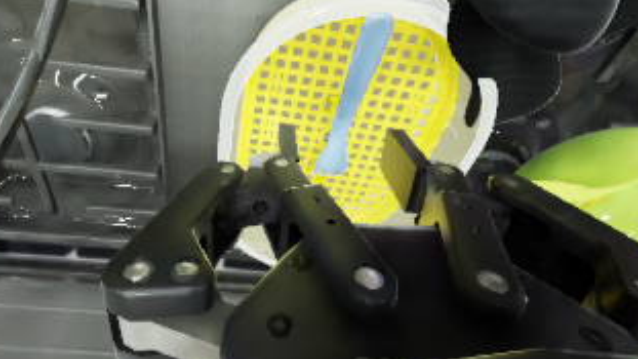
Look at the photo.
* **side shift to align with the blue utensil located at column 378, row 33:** 2.7 cm to the right
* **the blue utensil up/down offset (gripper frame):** 4.4 cm up
